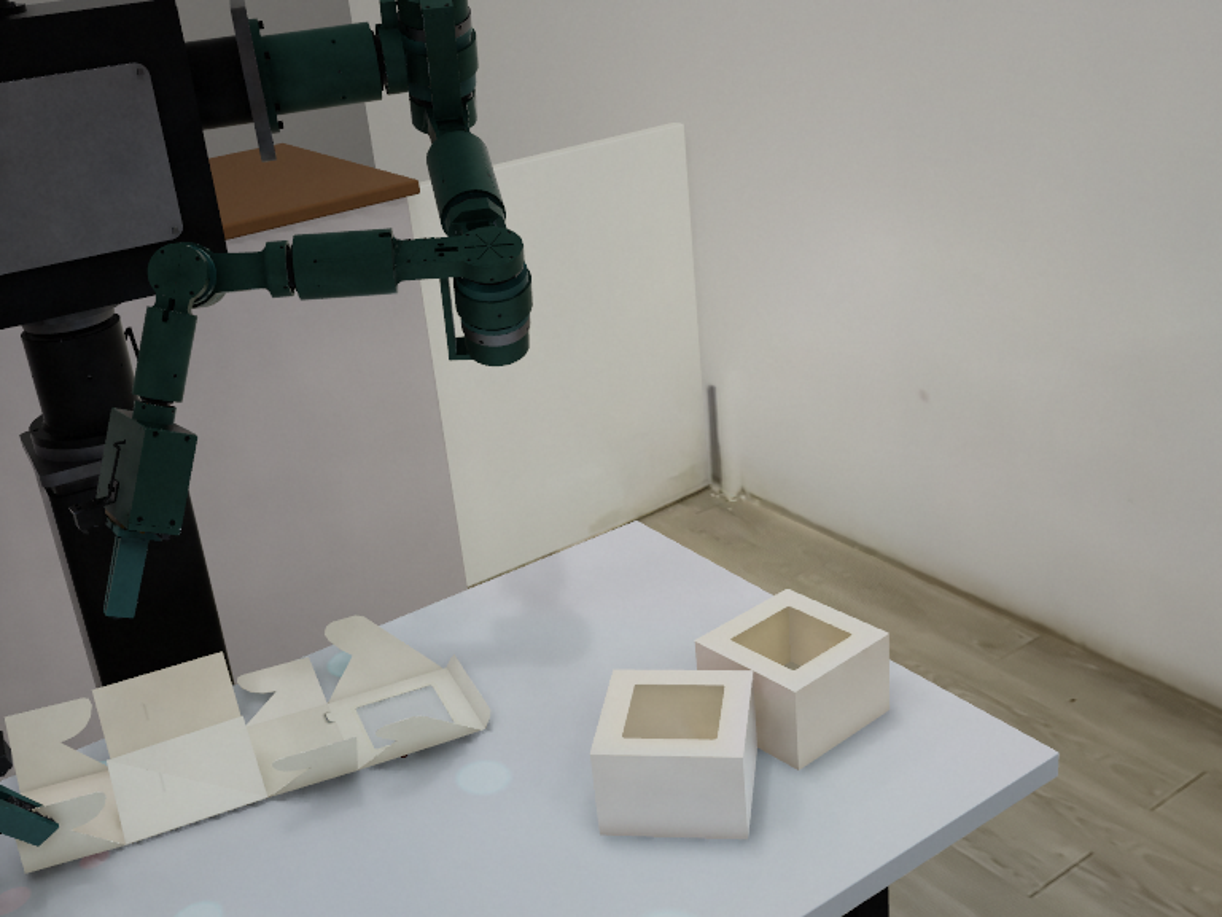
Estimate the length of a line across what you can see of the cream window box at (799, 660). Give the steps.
Actual size: about 14.5 cm
Edge pixels: (761, 603), (849, 736)
Size in pixels = sqrt((849 - 761)^2 + (736 - 603)^2) = 159 px
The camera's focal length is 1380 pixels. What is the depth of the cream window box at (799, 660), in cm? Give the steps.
Distance from the camera = focal length * actual size / size in pixels = 1380 * 14.5 / 159 = 125.8 cm
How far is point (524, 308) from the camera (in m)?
1.291
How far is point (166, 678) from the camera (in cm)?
128.3
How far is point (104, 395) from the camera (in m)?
1.453
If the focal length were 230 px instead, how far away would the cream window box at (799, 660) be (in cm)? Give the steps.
Distance from the camera = focal length * actual size / size in pixels = 230 * 14.5 / 159 = 21.0 cm
